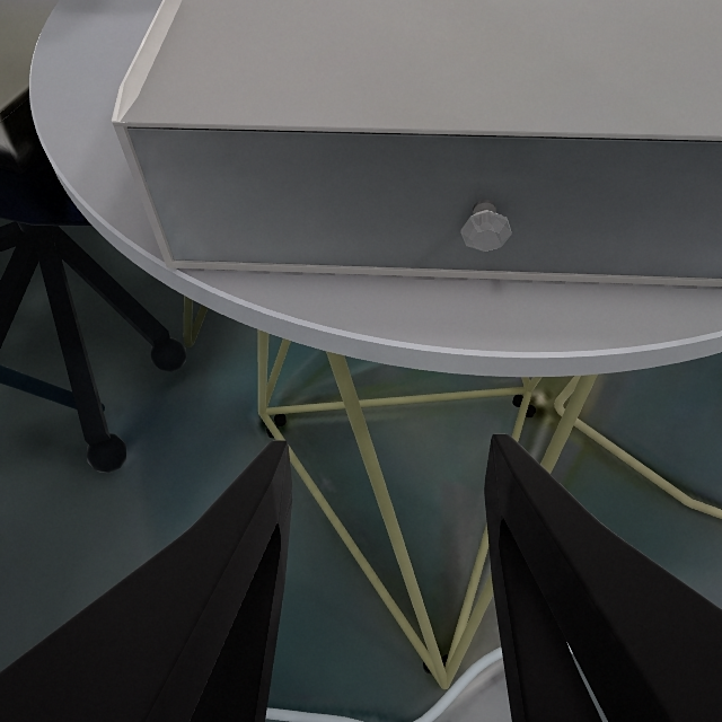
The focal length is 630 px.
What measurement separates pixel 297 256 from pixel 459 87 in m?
0.086

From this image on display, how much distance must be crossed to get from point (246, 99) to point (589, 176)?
4.59 inches

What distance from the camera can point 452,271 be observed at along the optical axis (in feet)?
0.819

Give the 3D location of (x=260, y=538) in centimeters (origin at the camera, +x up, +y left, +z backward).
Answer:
(-2.5, 1.4, -9.0)

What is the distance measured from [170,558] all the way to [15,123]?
0.699 meters

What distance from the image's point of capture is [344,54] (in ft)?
0.736

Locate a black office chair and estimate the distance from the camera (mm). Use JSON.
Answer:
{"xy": [29, 195], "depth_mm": 667}

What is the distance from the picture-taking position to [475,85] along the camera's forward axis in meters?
0.212

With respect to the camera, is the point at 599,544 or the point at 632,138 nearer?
the point at 599,544

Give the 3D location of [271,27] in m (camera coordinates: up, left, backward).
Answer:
(0.125, 0.034, -0.236)

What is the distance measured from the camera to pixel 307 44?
0.750 feet

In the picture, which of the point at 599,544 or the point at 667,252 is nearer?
the point at 599,544

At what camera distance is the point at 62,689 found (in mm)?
54

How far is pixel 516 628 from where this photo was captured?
0.095m

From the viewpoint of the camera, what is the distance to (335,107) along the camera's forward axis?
206 mm

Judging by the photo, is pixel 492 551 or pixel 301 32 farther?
pixel 301 32

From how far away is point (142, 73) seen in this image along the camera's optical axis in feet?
0.712

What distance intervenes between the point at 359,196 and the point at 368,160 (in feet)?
0.051
